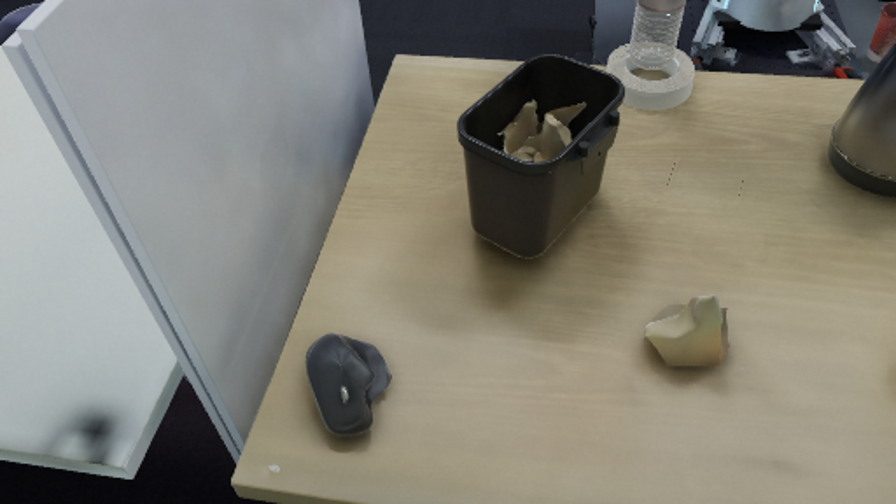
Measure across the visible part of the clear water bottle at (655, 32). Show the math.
True span ≈ 6.2 cm
Opposite edges: (632, 29), (676, 36)
Span in the image = √((676 − 632)² + (36 − 29)²) = 45 px
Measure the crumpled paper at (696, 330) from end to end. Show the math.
True span ≈ 8.8 cm
Opposite edges: (644, 330), (727, 330)
Span in the image = 727 − 644 = 83 px
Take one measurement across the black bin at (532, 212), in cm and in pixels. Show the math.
True span ≈ 24.0 cm
Opposite edges: (500, 248), (559, 54)
Span in the image = √((559 − 500)² + (248 − 54)²) = 203 px
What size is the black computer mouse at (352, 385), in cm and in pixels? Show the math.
True span ≈ 10.7 cm
Opposite edges: (335, 334), (367, 430)
Span in the image = √((367 − 335)² + (430 − 334)²) = 101 px
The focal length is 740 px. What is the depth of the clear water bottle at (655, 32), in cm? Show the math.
Depth = focal length × true span ÷ span in the image = 740 × 6.2 ÷ 45 = 102.0 cm
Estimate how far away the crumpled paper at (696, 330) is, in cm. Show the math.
Depth = focal length × true span ÷ span in the image = 740 × 8.8 ÷ 83 = 78.5 cm
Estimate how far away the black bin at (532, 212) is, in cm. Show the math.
Depth = focal length × true span ÷ span in the image = 740 × 24.0 ÷ 203 = 87.5 cm
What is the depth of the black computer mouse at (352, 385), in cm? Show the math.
Depth = focal length × true span ÷ span in the image = 740 × 10.7 ÷ 101 = 78.4 cm
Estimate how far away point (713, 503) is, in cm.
66.9
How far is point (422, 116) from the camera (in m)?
1.078
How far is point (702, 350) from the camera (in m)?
0.755
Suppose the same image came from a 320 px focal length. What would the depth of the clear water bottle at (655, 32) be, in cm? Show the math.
Depth = focal length × true span ÷ span in the image = 320 × 6.2 ÷ 45 = 44.1 cm
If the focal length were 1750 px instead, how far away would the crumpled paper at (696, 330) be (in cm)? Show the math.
Depth = focal length × true span ÷ span in the image = 1750 × 8.8 ÷ 83 = 185.5 cm
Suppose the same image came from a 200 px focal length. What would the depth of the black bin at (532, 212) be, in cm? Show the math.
Depth = focal length × true span ÷ span in the image = 200 × 24.0 ÷ 203 = 23.6 cm
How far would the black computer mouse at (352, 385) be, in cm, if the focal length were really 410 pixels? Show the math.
Depth = focal length × true span ÷ span in the image = 410 × 10.7 ÷ 101 = 43.4 cm
